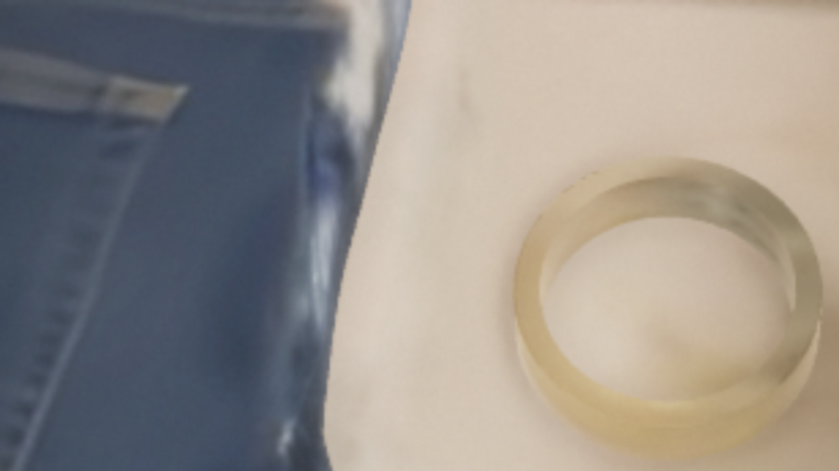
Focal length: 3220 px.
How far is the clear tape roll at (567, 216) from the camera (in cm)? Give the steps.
Actual size: about 9.1 cm
Edges: (515, 307), (821, 307)
Size in pixels = 821 - 515 = 306 px
Distance = focal length * actual size / size in pixels = 3220 * 9.1 / 306 = 95.8 cm
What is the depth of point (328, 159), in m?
0.946
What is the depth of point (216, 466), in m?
0.906
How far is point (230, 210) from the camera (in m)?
0.927
